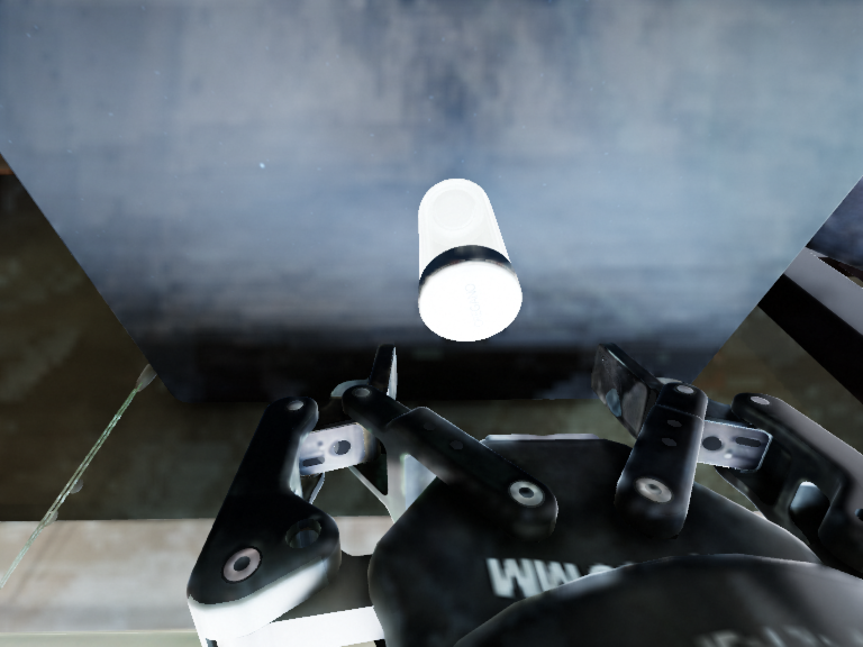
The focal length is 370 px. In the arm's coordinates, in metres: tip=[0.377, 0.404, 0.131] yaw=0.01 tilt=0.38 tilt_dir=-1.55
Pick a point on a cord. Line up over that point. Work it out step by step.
Cord: at (147, 380)
Spot straight below the gripper: (469, 247)
Error right in the picture ≈ -0.264 m
Error up in the picture ≈ -0.131 m
Picture right, in the arm's axes = (cos(yaw), sin(yaw)) = (cos(0.01), sin(0.01)) = (1.000, 0.010)
Picture up, in the arm's axes = (-sin(yaw), cos(yaw)) = (-0.010, 1.000)
Move = error right × picture right + error up × picture up = -0.264 × (1.000, 0.010) + (-0.131) × (-0.010, 1.000) = (-0.263, -0.134) m
Goal = tip + move = (0.377, 0.404) + (-0.263, -0.134) = (0.114, 0.270) m
Length of the move = √((-0.263)² + (-0.134)²) = 0.295 m
Lined up before the move (within 0.02 m)? 0.295 ≥ 0.02, so no
